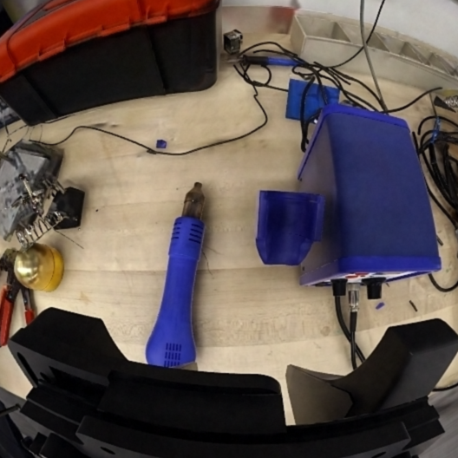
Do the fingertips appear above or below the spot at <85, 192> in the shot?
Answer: below
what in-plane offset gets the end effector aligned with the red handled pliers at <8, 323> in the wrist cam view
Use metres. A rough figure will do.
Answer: 0.38 m to the left, then 0.08 m down
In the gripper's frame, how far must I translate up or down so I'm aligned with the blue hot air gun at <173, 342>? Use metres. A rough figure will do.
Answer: 0.05 m down
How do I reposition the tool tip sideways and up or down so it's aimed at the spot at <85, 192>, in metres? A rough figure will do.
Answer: 0.24 m to the left, then 0.09 m up
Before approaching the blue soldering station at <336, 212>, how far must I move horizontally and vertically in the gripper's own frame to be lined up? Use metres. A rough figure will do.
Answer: 0.07 m to the right, then 0.09 m up
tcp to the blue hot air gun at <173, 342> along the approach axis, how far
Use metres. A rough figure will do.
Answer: 0.07 m
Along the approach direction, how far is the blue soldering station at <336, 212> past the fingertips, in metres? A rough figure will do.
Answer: 0.06 m
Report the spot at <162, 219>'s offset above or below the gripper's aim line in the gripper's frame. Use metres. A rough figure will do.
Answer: 0.05 m up
